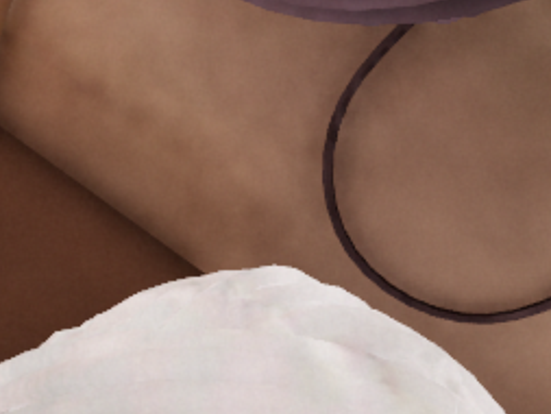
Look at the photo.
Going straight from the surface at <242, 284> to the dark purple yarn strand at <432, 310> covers 85 mm.
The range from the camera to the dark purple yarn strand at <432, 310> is 149 mm.
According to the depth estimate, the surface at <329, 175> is 139 mm from the camera.
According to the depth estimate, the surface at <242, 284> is 73 mm from the camera.
